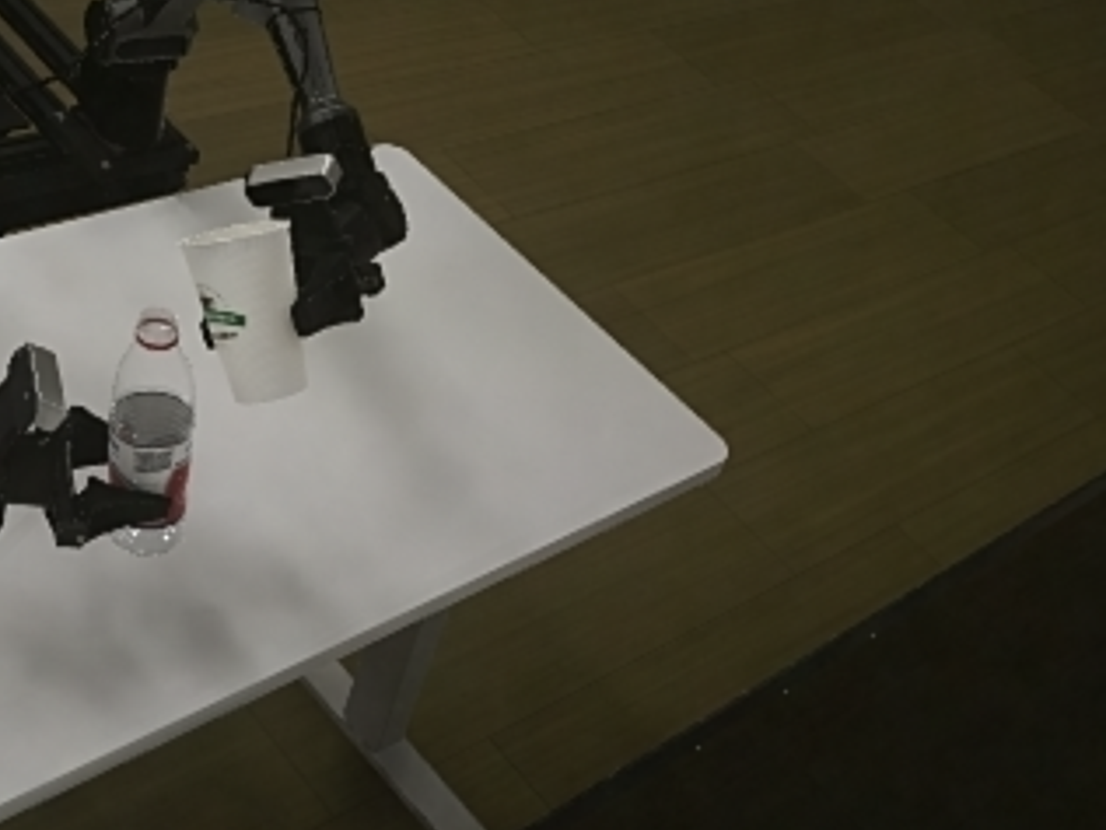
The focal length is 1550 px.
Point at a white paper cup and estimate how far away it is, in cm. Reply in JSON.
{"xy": [257, 302], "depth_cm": 110.1}
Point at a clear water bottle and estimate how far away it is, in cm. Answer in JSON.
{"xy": [134, 450], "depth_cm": 116.6}
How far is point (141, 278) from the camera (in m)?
1.585
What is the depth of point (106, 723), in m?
1.223
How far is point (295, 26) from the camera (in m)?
1.296
